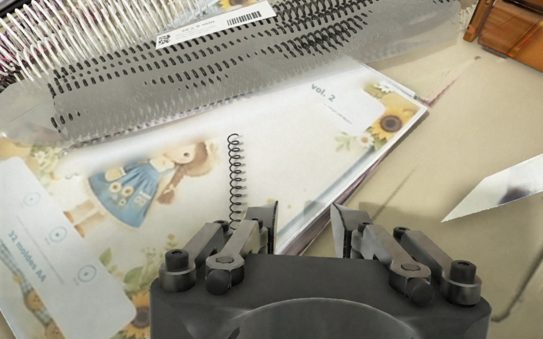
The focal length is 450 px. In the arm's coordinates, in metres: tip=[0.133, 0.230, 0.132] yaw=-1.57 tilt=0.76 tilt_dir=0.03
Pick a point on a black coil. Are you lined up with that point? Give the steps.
Black coil: pixel (239, 187)
Spot straight below the gripper: (302, 248)
Gap right in the picture: about -0.041 m
Gap up in the picture: about 0.033 m
Picture right, in the arm's axes = (cos(yaw), sin(yaw)) = (cos(-1.57), sin(-1.57)) = (0.001, -1.000)
Picture up, in the arm's axes = (-sin(yaw), cos(yaw)) = (1.000, 0.001)
Move = gap right * picture right + gap up * picture up = -0.041 * (0.001, -1.000) + 0.033 * (1.000, 0.001) = (0.033, 0.041) m
Target = tip + move = (0.133, 0.230) + (0.033, 0.041) = (0.166, 0.271) m
Length of the move = sqrt(0.033^2 + 0.041^2) = 0.053 m
Lined up (within 0.02 m)? 0.053 >= 0.02, so no
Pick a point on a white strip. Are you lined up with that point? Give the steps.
White strip: pixel (480, 197)
Spot straight below the gripper: (302, 248)
Gap right in the picture: about 0.108 m
Gap up in the picture: about 0.027 m
Picture right, in the arm's axes = (cos(yaw), sin(yaw)) = (cos(-1.57), sin(-1.57)) = (0.001, -1.000)
Picture up, in the arm's axes = (-sin(yaw), cos(yaw)) = (1.000, 0.001)
Move = gap right * picture right + gap up * picture up = 0.108 * (0.001, -1.000) + 0.027 * (1.000, 0.001) = (0.027, -0.108) m
Target = tip + move = (0.133, 0.230) + (0.027, -0.108) = (0.160, 0.122) m
Length of the move = sqrt(0.027^2 + (-0.108)^2) = 0.111 m
Lined up (within 0.02 m)? 0.111 >= 0.02, so no
